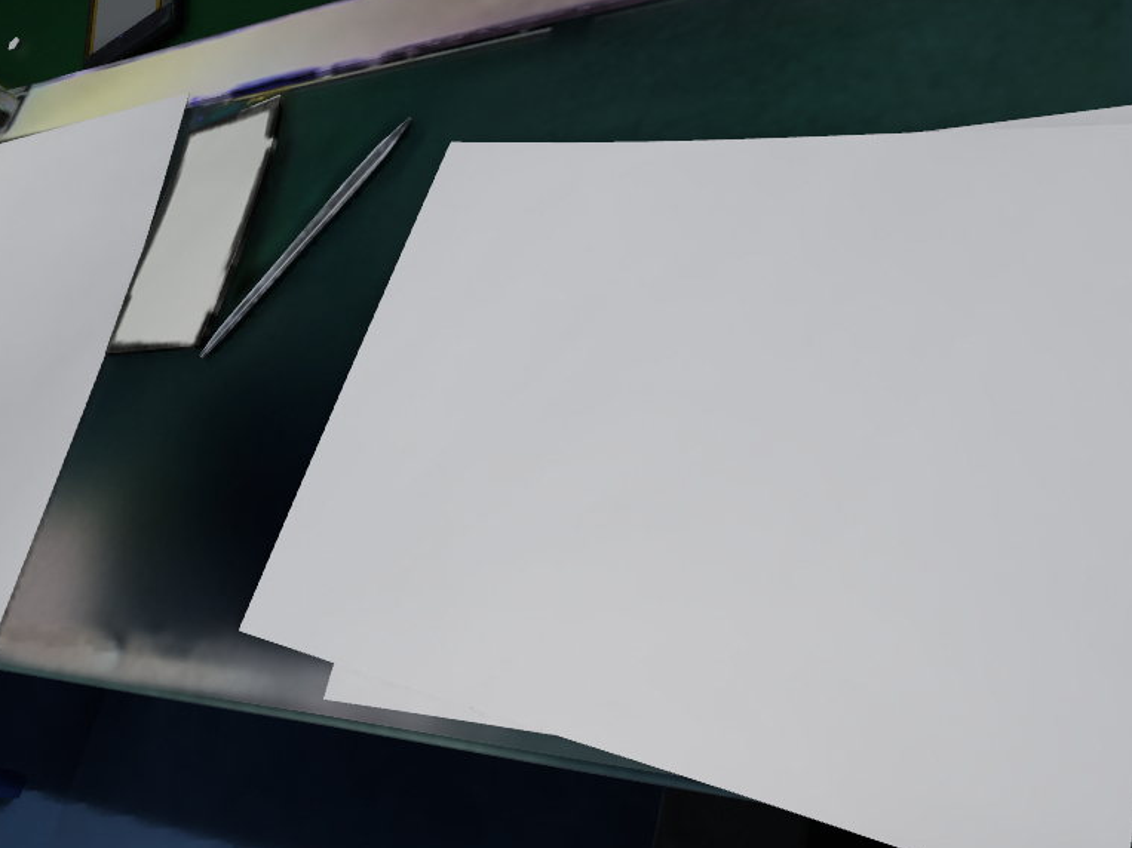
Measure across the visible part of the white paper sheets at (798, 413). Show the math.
Physical size ~ 20.8 cm
Opposite edges: (679, 773), (891, 133)
Apparent size = sqrt((891 - 679)**2 + (773 - 133)**2) = 674 px
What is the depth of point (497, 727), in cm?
33.6
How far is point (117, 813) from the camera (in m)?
1.405
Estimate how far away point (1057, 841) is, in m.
0.251
